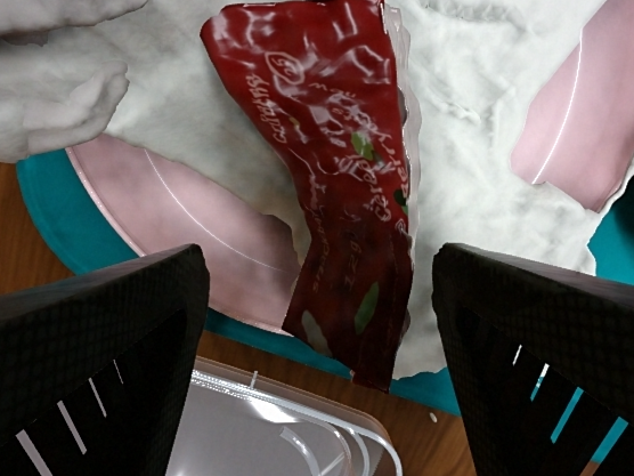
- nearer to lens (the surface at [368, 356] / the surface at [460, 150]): the surface at [368, 356]
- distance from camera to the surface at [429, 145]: 10.1 cm
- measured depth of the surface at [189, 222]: 12.9 cm
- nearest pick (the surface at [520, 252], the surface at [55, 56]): the surface at [55, 56]
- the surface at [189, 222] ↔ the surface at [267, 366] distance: 7.3 cm
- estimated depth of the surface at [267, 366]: 15.5 cm
